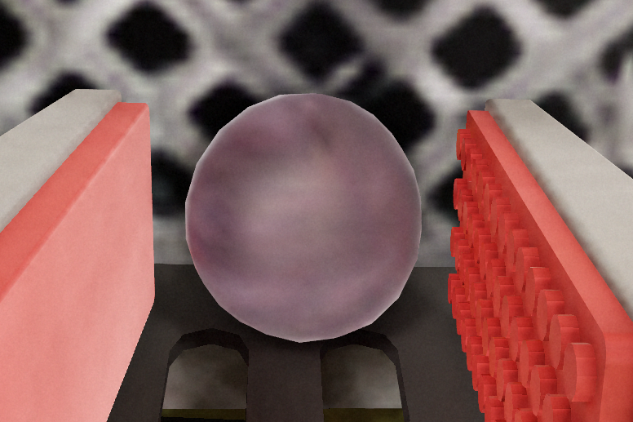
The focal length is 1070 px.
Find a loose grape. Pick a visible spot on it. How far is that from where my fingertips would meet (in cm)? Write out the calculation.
Where the fingertips would meet: at (301, 213), depth ≈ 10.8 cm
Loose grape: at (340, 250), depth ≈ 10.4 cm
Forward = object depth - fingertip depth = 10.4 - 10.8 = -0.4 cm
Right of the fingertips ≈ 0.4 cm
Down from the fingertips ≈ 0.4 cm
Straight-line distance = √(forward² + right² + down²) = √((-0.4)² + 0.4² + 0.4²) = 0.7 cm
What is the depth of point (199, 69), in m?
0.121
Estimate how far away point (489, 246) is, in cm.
8.8
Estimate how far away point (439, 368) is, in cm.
11.6
